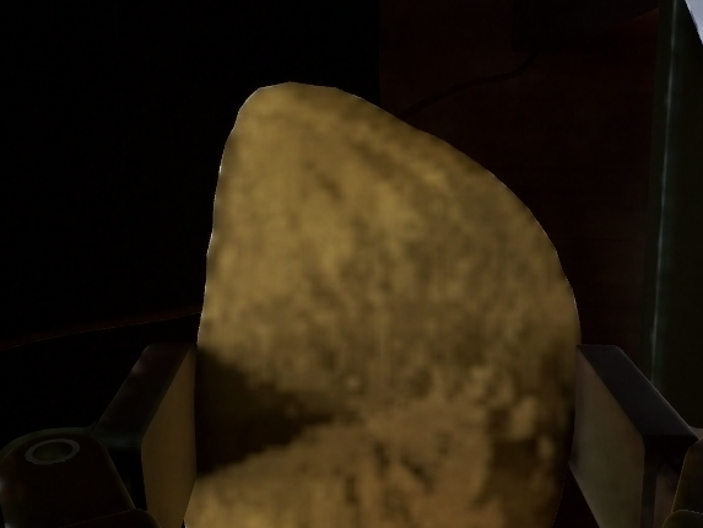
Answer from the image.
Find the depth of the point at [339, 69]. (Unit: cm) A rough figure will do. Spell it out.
Fifty-five centimetres.
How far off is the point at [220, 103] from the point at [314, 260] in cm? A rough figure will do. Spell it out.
Forty-five centimetres.
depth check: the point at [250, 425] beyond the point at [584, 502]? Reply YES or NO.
NO.
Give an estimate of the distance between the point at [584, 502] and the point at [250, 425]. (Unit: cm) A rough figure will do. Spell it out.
One hundred two centimetres.
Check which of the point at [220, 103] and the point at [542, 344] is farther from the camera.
The point at [220, 103].
